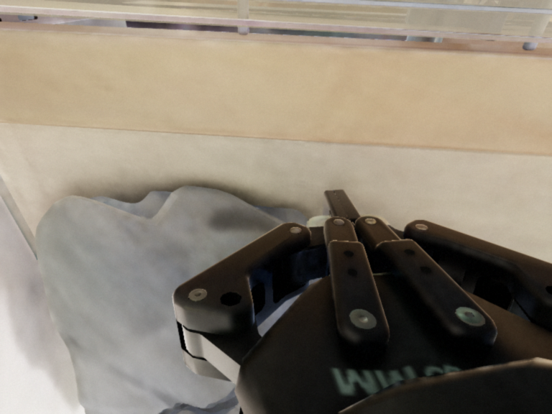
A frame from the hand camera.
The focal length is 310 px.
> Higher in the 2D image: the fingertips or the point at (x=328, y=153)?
the point at (x=328, y=153)
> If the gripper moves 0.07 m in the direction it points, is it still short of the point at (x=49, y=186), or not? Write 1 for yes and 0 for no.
0
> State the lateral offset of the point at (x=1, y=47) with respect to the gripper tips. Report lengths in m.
0.165 left
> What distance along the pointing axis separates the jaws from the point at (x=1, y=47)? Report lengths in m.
0.016
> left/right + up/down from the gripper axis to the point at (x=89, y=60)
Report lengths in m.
0.123 left and 0.074 up
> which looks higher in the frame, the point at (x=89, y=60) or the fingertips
the point at (x=89, y=60)
